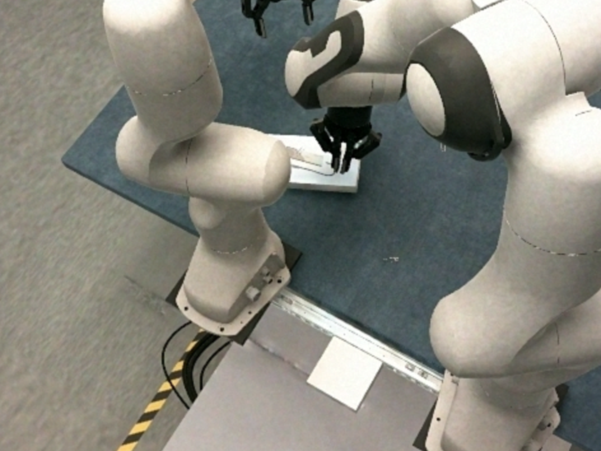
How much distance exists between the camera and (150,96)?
0.764m

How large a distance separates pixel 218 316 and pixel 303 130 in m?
0.438

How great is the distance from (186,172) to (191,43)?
217 millimetres

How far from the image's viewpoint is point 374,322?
1.168 meters

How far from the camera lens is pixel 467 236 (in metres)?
1.223

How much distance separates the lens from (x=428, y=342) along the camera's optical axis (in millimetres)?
1141

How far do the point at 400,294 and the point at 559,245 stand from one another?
59.5 centimetres

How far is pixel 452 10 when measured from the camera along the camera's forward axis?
0.625m

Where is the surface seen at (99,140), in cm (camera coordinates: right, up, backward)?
(-42.7, 18.0, -143.1)

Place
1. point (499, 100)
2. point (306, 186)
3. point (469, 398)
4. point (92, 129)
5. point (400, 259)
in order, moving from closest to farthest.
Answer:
point (499, 100)
point (469, 398)
point (400, 259)
point (306, 186)
point (92, 129)

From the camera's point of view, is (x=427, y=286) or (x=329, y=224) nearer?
(x=427, y=286)

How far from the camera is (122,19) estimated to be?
0.693m

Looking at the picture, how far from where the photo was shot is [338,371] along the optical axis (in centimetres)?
117.3

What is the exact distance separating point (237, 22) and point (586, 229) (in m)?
1.135

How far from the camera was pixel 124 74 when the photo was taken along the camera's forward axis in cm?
75.5

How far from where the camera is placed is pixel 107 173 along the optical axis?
1388mm

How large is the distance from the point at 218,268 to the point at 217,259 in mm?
16

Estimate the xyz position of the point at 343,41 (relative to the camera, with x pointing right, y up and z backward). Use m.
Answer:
(0.050, 0.214, -0.786)

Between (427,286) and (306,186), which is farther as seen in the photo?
(306,186)

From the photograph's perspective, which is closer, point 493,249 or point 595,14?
point 595,14

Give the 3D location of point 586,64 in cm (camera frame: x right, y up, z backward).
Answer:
(23.9, 13.4, -56.6)

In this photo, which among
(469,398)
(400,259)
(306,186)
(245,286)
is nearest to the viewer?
(469,398)

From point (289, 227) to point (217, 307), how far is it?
0.226m
